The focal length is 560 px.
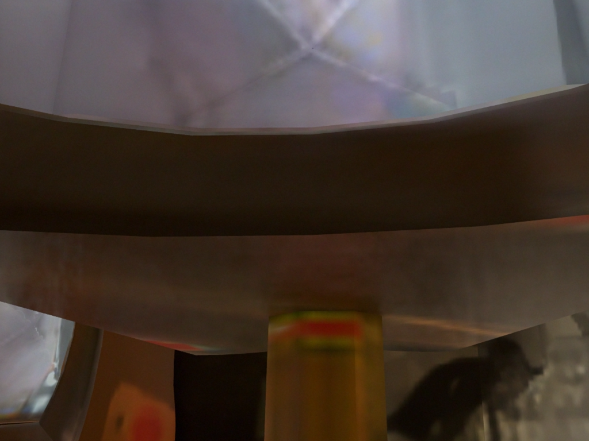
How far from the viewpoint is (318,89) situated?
0.262 feet

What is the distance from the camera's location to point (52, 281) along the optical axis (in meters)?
0.061

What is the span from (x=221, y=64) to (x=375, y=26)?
0.024 meters

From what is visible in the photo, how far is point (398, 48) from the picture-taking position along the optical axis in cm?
8.1

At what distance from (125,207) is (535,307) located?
0.061 meters

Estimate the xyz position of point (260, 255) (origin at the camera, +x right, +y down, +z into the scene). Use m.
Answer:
(-0.003, 0.003, 0.051)

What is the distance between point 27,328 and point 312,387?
16.5 cm

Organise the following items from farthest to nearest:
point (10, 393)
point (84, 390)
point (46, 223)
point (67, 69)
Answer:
point (10, 393) → point (84, 390) → point (67, 69) → point (46, 223)

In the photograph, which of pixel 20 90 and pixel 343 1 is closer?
pixel 20 90

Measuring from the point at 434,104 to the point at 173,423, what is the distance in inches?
9.09

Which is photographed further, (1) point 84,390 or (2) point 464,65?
(1) point 84,390

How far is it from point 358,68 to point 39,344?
0.545 ft

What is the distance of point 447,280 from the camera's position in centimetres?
6.2

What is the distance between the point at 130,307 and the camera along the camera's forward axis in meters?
0.077

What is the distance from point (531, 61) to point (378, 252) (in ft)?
0.118

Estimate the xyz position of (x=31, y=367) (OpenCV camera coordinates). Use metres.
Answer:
(-0.089, 0.050, 0.189)

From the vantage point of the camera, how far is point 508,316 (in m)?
0.088

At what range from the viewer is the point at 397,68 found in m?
0.080

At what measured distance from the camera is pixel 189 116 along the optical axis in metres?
0.077

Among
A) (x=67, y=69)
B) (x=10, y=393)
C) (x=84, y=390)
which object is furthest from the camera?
(x=10, y=393)

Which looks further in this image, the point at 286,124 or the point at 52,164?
the point at 286,124

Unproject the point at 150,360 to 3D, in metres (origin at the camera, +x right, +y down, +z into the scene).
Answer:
(-0.057, 0.056, 0.222)

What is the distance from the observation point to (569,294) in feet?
0.232
